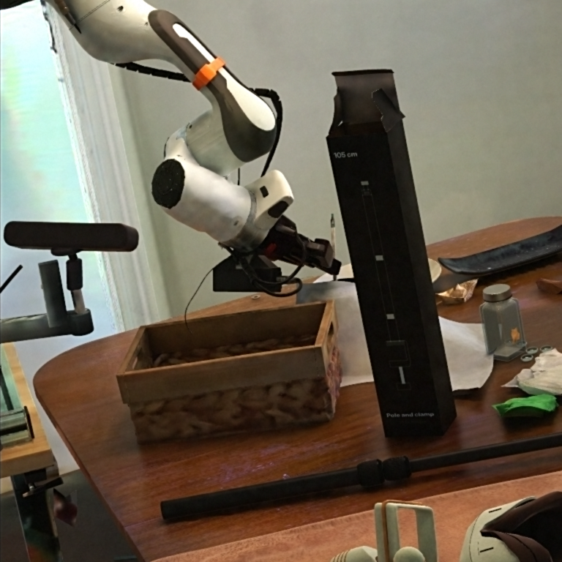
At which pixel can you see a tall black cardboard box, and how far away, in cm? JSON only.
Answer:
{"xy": [391, 289], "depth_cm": 280.0}

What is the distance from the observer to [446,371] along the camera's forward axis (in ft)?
9.45

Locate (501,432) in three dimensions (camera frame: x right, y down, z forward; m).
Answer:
(0.298, 0.204, 2.834)

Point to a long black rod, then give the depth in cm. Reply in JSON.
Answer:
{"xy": [364, 471], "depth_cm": 273.0}

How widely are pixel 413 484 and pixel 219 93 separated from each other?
661 millimetres

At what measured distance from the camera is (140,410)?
300.5cm

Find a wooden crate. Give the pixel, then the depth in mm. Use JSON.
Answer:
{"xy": [265, 358], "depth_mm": 2950}

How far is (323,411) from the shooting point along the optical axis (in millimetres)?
2973

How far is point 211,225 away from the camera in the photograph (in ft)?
9.97

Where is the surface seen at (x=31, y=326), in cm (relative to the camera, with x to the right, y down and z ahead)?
(-29.8, 5.4, 251.0)

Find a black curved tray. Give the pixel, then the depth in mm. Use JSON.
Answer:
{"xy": [531, 252], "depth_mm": 3468}

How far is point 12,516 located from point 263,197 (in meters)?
2.00

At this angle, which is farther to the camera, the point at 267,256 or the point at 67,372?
the point at 67,372

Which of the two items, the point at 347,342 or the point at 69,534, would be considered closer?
the point at 347,342

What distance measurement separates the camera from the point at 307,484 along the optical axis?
107.88 inches

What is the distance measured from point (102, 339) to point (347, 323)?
51.8 cm

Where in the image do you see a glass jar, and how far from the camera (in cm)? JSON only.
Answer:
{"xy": [497, 322], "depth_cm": 304.5}

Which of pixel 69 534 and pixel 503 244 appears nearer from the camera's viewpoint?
pixel 503 244

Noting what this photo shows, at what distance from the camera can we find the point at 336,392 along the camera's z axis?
3051 mm

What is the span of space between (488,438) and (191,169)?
58.2 cm

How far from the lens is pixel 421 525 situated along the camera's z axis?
2493mm

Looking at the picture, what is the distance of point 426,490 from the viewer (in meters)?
2.71
